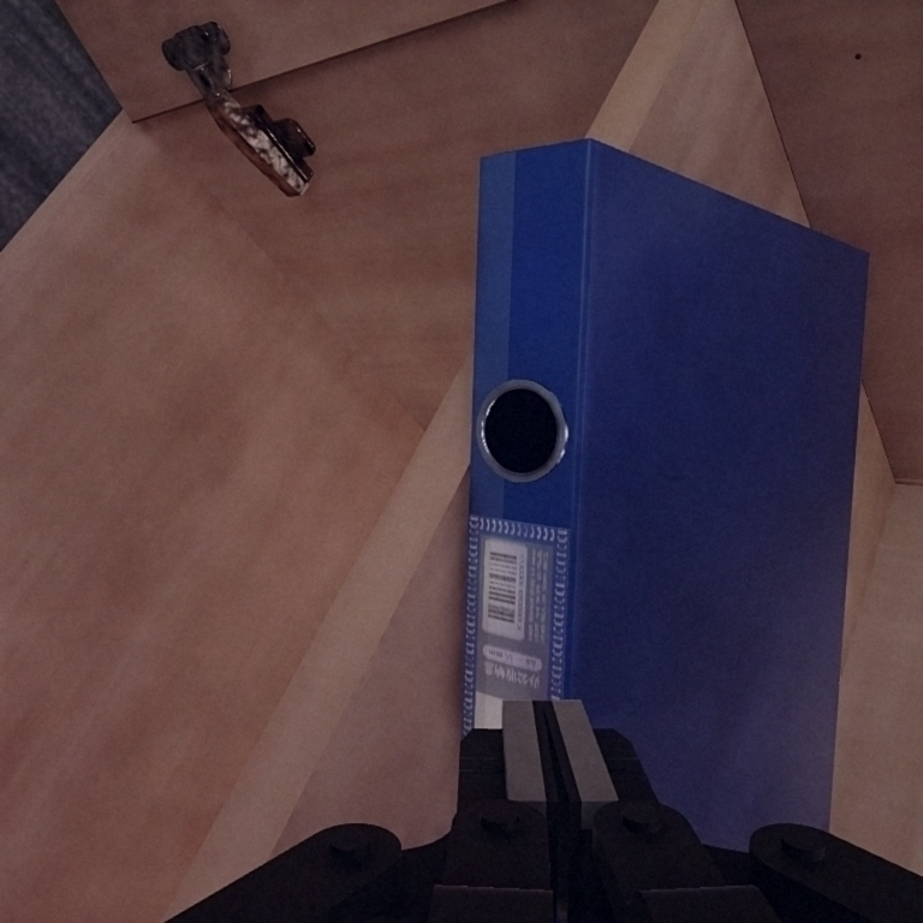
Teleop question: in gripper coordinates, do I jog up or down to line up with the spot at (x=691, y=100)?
Up
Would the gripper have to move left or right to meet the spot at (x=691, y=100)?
Right
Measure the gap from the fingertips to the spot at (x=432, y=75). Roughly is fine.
42 centimetres
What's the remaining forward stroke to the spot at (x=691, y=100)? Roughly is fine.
23 centimetres
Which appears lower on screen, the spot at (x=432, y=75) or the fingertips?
The fingertips
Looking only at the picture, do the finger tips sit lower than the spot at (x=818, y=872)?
No
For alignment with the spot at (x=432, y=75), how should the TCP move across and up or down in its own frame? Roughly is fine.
Left by 3 centimetres and up by 21 centimetres
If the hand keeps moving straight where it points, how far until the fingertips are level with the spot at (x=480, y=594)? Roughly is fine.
12 centimetres
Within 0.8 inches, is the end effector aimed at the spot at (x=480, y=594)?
Yes
